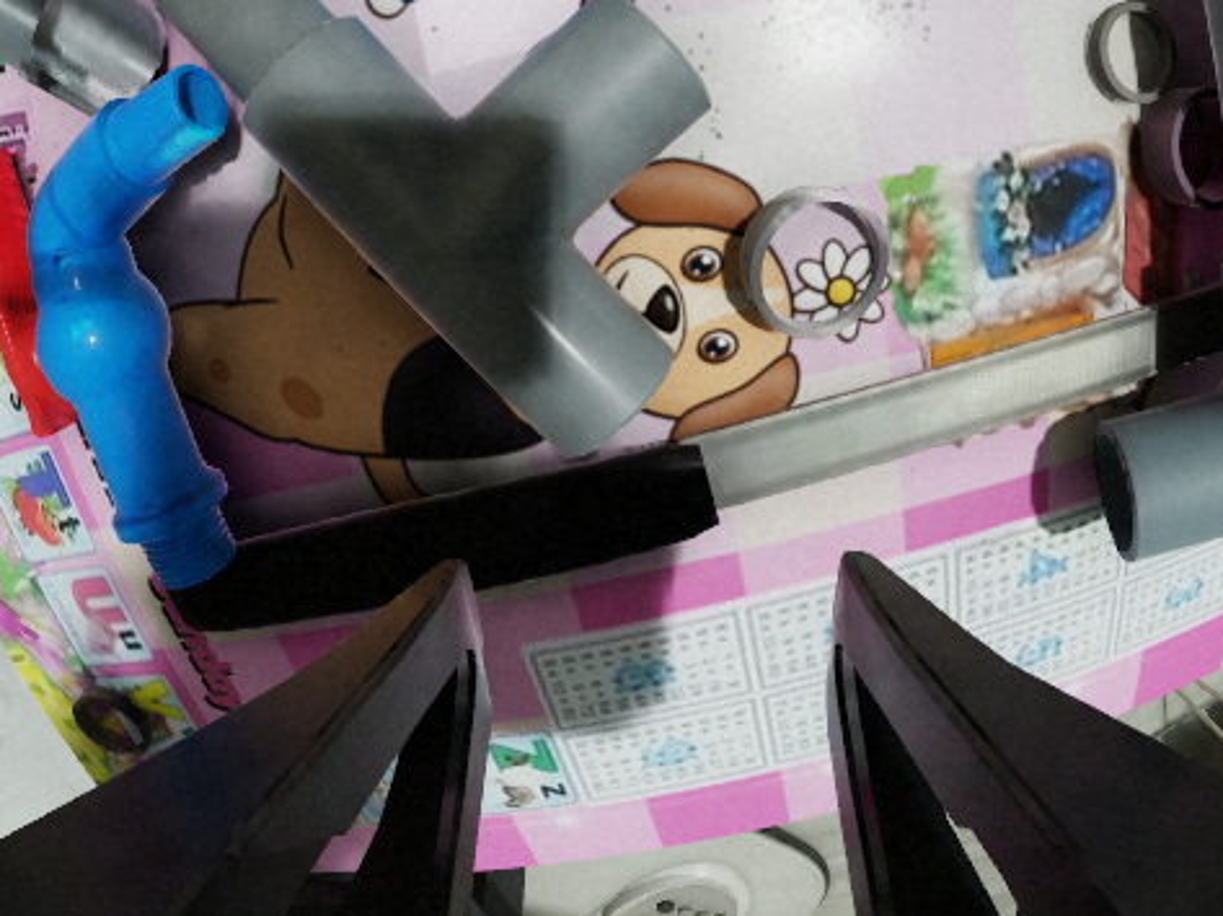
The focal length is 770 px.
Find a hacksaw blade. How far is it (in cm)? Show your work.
Position in the image: (350, 573)
Edge pixels: (693, 432), (717, 525)
Span in pixels = sqrt((717 - 693)^2 + (525 - 432)^2) = 96 px
Real span: about 1.9 cm
Distance from the camera = focal length * real span / span in pixels = 770 * 1.9 / 96 = 15.2 cm
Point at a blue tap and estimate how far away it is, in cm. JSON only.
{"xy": [53, 265], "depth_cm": 10.6}
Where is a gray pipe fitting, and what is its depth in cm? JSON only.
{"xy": [125, 29], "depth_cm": 10.9}
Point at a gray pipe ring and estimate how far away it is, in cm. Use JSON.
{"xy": [779, 213], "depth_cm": 12.8}
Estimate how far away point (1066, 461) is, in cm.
16.5
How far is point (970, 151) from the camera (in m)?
0.140
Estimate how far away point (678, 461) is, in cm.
14.5
